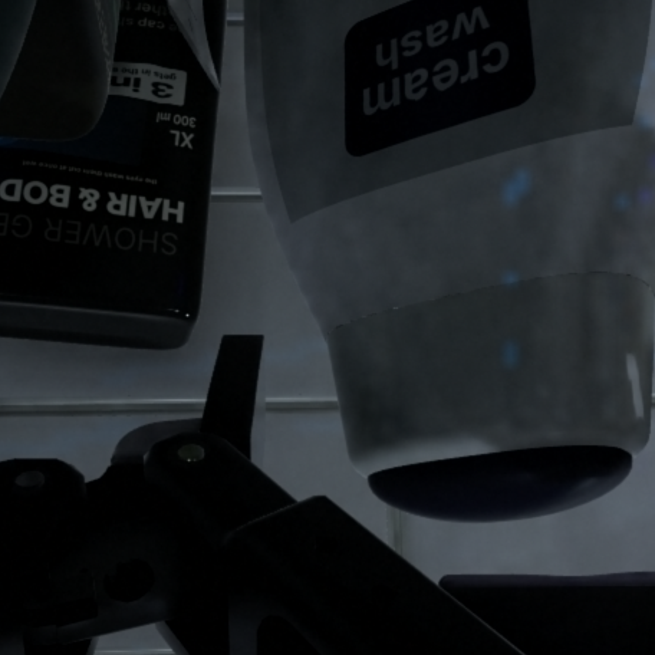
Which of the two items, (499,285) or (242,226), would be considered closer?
(499,285)

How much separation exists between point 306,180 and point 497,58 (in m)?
0.04

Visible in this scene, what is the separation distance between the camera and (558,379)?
13.7 cm

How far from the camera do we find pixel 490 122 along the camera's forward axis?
15.4 centimetres

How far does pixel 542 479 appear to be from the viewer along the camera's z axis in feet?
0.45

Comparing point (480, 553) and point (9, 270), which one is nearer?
point (9, 270)

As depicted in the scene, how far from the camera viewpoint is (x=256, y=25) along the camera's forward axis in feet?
0.65

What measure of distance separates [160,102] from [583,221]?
156 mm

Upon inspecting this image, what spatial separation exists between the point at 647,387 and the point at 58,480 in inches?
3.56

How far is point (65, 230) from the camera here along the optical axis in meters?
0.24

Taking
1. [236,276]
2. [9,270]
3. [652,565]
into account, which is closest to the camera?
[9,270]

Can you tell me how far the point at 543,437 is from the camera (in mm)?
137

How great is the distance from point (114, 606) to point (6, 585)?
0.080ft

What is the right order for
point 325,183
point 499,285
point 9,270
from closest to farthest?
point 499,285 → point 325,183 → point 9,270

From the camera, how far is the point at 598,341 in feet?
0.45

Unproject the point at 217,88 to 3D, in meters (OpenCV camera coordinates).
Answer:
(-0.033, -0.071, 0.267)

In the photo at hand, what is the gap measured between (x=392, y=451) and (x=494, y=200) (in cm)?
4.5

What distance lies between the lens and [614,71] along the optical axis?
146 millimetres

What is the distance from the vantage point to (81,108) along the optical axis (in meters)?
0.20

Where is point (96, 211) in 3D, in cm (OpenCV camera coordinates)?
(-6.2, -3.1, 24.4)

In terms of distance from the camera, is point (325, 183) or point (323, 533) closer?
point (323, 533)

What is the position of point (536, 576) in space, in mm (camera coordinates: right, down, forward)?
(23, 28, 100)

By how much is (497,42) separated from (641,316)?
0.181ft
